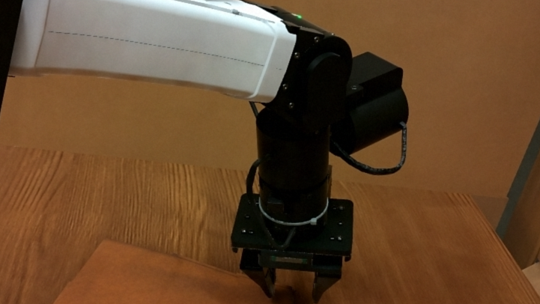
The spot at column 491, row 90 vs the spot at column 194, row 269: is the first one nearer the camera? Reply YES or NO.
NO.
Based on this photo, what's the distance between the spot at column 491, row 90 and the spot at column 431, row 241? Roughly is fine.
I get 21 cm.
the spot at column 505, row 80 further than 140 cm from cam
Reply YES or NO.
NO.
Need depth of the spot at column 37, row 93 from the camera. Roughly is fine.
That's 75 cm.
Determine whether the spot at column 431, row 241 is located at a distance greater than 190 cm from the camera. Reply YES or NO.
NO.
